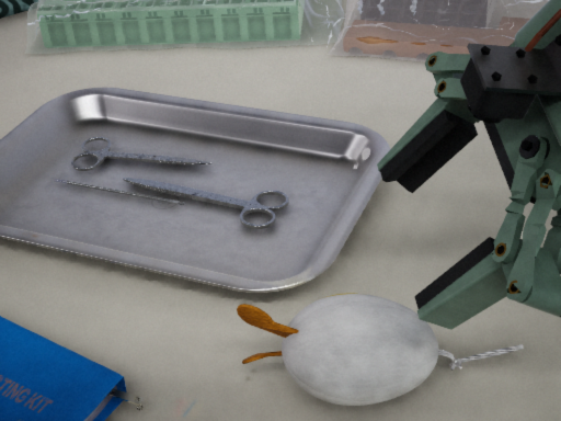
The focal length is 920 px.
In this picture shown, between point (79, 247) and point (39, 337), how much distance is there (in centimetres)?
8.0

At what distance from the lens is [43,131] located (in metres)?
0.77

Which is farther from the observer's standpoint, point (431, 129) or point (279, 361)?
point (279, 361)

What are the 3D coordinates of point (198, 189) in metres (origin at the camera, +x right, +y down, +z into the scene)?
(-0.062, -0.016, 0.706)

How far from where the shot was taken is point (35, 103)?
841mm

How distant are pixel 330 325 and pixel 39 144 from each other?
374 mm

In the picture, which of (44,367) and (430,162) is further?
(44,367)

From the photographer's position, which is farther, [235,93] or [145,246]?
[235,93]

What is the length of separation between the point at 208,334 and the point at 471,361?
161mm

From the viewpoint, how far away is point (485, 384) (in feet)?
1.73

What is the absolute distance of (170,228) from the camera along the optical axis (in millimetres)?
667

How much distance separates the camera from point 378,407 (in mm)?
518

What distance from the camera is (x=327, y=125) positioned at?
0.73m

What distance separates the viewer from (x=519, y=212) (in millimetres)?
387

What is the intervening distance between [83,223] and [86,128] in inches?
5.51

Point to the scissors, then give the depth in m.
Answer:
[225,201], 0.682 m

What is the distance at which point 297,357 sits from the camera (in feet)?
1.60

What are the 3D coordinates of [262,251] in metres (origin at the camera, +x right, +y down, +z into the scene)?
(-0.012, 0.028, 0.638)
